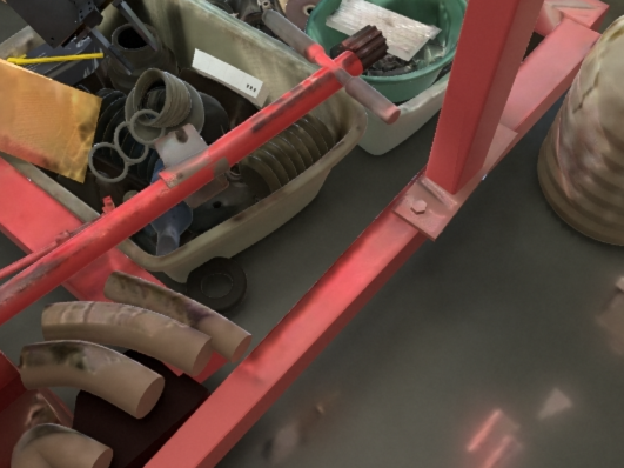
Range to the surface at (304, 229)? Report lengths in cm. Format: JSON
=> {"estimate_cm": 104.2}
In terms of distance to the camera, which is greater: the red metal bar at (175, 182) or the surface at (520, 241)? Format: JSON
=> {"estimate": "surface at (520, 241)"}
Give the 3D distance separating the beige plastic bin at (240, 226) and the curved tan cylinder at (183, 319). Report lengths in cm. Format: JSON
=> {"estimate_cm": 17.8}
